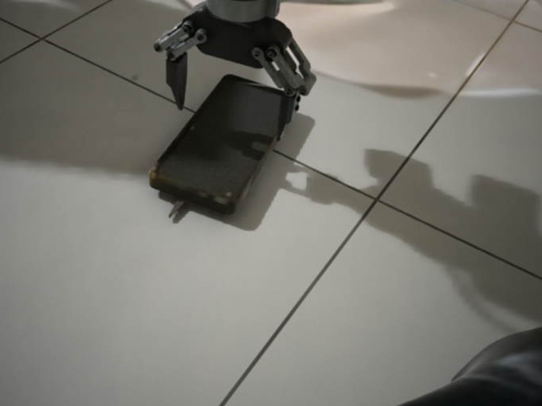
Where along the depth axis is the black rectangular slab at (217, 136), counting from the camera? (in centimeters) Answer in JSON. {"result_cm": 66.6}
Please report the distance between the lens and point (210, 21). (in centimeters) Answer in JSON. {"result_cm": 57.8}
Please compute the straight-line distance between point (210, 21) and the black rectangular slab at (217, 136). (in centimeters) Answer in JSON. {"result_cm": 12.5}
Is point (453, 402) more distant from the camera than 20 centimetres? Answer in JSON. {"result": true}
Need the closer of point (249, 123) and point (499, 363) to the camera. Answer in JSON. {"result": "point (499, 363)"}
